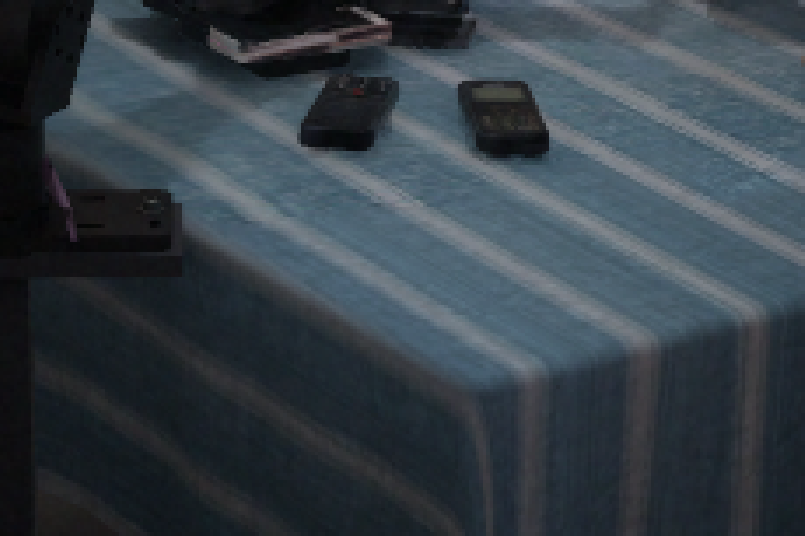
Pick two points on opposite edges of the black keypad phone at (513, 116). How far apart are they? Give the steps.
Actual size ≈ 4.8 cm
Edge pixels: (466, 122), (541, 113)
Size in pixels = √((541 − 466)² + (122 − 113)²) = 76 px
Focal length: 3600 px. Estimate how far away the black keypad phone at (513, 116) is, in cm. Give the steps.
Distance = focal length × actual size / size in pixels = 3600 × 4.8 / 76 = 227.4 cm
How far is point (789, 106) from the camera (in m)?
2.22
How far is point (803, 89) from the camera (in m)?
2.25
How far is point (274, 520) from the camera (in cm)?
198.4
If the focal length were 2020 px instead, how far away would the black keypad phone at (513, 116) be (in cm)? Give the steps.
Distance = focal length × actual size / size in pixels = 2020 × 4.8 / 76 = 127.6 cm
